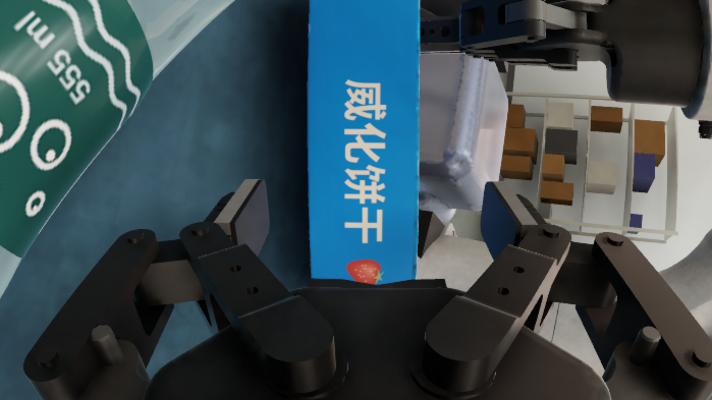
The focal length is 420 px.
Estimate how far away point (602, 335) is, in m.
0.093
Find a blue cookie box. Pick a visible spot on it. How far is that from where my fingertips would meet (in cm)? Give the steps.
Where the fingertips would meet: pixel (375, 199), depth ≈ 15.6 cm
Blue cookie box: pixel (343, 49), depth ≈ 17.1 cm
Ahead = object depth − fingertip depth = 17.1 − 15.6 = 1.5 cm
Right of the fingertips ≈ -1.4 cm
Down from the fingertips ≈ -6.3 cm
Distance = √(ahead² + right² + down²) = √(1.5² + (-1.4)² + (-6.3)²) = 6.6 cm
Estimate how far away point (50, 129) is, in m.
0.069
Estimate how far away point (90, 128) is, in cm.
8.2
